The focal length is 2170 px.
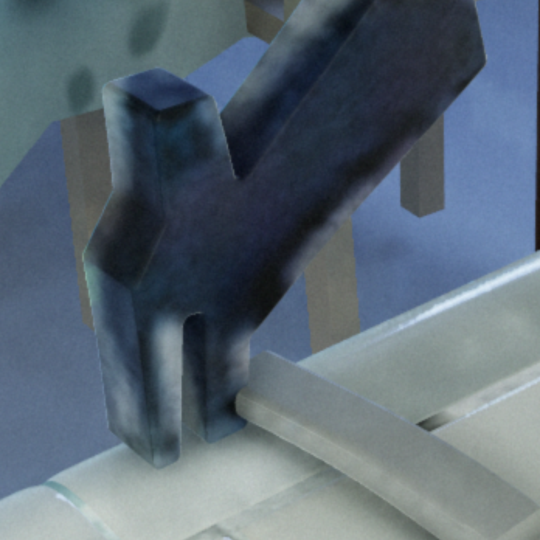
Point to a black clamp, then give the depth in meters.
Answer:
(199, 281), 0.447 meters

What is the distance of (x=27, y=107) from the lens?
5.119ft

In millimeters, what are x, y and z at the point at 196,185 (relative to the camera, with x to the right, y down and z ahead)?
(-15, -17, 435)

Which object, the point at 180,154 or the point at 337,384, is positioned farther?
the point at 337,384

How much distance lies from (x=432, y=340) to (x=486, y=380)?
0.71 inches

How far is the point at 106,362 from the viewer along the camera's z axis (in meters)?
0.462

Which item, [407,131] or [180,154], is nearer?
[180,154]

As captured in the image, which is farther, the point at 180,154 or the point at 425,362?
the point at 425,362

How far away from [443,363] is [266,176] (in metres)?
0.074

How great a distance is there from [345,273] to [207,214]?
49.81 inches

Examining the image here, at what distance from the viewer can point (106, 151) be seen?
203.1cm

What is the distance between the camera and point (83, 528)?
1.475 feet

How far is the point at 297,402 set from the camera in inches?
18.19

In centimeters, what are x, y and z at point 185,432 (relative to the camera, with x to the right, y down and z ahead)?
(-1.8, 3.5, 47.5)

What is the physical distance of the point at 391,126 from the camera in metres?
0.465

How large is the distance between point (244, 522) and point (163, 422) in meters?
0.027

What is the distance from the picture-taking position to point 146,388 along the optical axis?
0.451 metres

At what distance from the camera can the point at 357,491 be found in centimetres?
45.8
